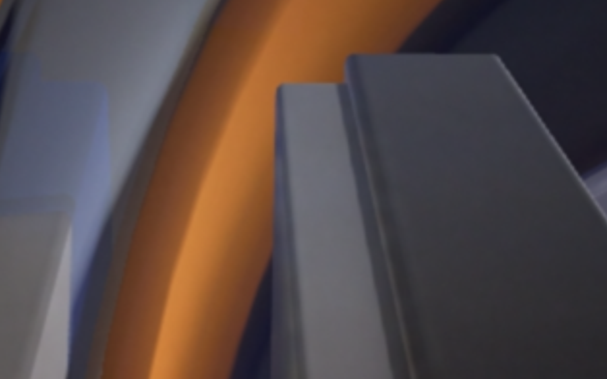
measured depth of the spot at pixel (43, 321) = 4.2 cm
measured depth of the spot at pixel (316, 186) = 5.1 cm
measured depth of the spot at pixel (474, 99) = 5.8 cm
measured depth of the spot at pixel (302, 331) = 4.1 cm
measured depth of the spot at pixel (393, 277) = 4.4 cm
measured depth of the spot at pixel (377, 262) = 4.6 cm
